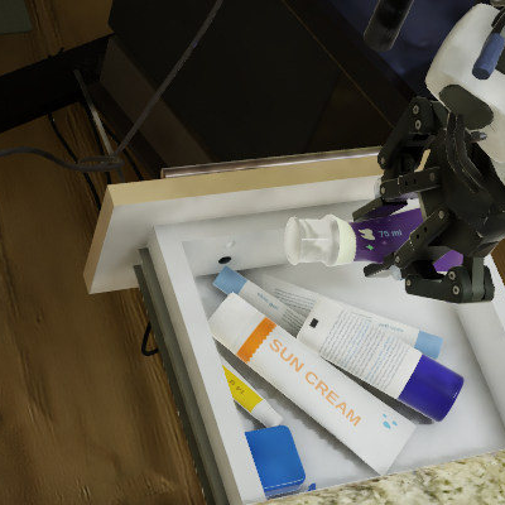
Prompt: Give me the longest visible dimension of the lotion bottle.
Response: around 11.8 centimetres

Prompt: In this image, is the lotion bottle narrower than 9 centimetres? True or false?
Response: true

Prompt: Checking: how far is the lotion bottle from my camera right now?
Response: around 99.7 centimetres

